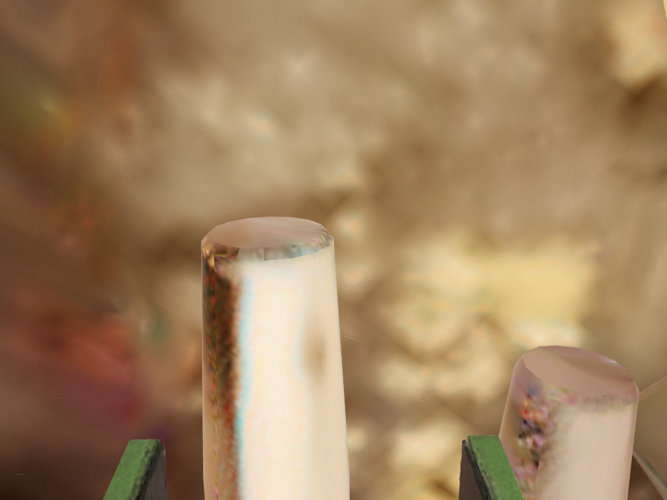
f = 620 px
(1) Say the depth of the wooden handle at (299, 441). Answer in a sentence.
Solution: I'd say 6.2 inches.
(2) Work out whether the spot at (245, 482) or the spot at (481, 477) is the more distant one. Answer in a sentence.
Solution: The spot at (245, 482), it's more distant.
(3) Which is nearer in depth, the spot at (134, 446) or the spot at (572, 396)? Tell me briefly.
Solution: Looks like the spot at (134, 446).
(4) Say the depth of the spot at (238, 400). Answer in a sentence.
Solution: The camera is 6.0 inches from the spot at (238, 400).
